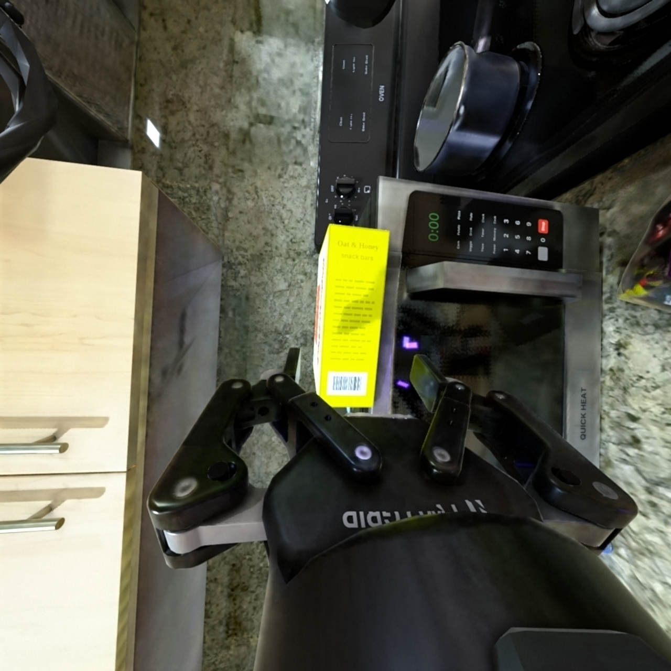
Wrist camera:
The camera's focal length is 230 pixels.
Need to know if the dark pot seen at x=474, y=125 is further from the camera than the surface at x=360, y=234. (Y/N)
Y
Which is closer: the surface at x=239, y=662, the yellow box seen at x=345, y=386?
yellow box seen at x=345, y=386
The surface at x=553, y=242 or the surface at x=36, y=598, farther from camera?
surface at x=36, y=598
what depth is the surface at x=28, y=257 at
Measure in inches. Number only.
11.4
Is the gap between the camera and the surface at x=18, y=553 smaller than 7.1 inches? (Y/N)
N
